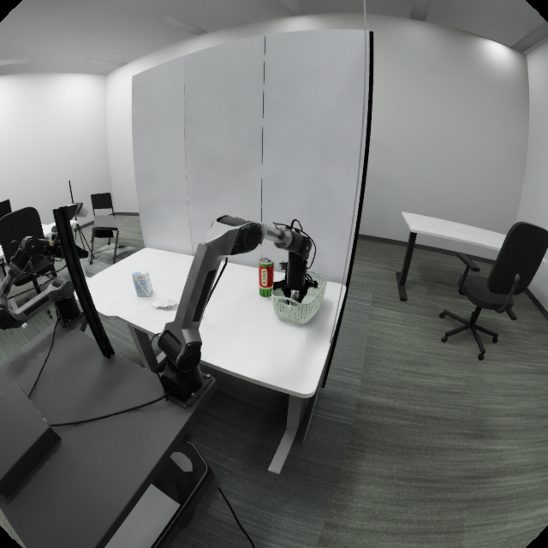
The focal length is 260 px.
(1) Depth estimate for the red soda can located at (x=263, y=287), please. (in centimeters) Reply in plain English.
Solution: Close to 95.3 cm.
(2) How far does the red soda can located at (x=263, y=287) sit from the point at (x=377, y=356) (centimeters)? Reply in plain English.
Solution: ~118.2 cm
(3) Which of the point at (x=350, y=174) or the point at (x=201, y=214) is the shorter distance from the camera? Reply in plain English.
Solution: Pretty sure it's the point at (x=350, y=174).
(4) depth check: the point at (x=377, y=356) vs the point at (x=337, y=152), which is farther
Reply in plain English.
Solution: The point at (x=377, y=356) lies farther out.
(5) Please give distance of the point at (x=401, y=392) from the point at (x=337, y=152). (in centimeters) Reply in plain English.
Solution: I'd say 141.6 cm.
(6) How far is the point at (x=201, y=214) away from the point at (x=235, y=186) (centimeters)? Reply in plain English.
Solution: About 24.3 cm apart.
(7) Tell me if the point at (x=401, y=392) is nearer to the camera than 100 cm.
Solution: No
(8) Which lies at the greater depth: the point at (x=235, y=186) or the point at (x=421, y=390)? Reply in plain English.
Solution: The point at (x=421, y=390), it's more distant.
